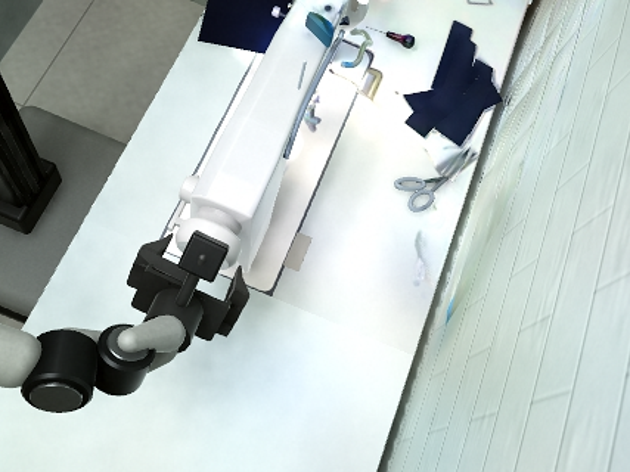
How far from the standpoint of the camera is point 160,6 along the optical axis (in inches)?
81.94

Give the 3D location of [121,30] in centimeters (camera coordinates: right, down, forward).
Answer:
(-56.6, -60.3, 203.2)

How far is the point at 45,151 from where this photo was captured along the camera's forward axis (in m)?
1.649

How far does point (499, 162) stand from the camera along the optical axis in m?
1.079

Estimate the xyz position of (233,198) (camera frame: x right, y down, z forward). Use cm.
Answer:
(-9.8, -4.5, 83.7)

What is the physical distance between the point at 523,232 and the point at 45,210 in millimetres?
1171

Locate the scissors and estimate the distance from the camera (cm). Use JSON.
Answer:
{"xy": [453, 173], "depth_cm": 114.4}

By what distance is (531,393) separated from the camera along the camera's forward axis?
1.963 ft

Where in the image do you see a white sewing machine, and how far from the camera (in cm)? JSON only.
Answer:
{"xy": [250, 152], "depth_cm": 86.2}

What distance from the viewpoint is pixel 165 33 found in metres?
2.051

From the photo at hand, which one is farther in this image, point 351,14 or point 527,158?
point 351,14

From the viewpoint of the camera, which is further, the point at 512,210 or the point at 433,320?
the point at 433,320

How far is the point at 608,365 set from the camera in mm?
487

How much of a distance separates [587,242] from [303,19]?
0.520m

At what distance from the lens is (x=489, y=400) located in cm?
69.5

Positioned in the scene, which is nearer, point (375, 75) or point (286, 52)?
point (286, 52)

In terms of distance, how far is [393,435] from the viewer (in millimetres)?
1034

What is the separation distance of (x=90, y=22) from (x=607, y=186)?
1773 mm

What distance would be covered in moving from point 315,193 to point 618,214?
1.920 ft
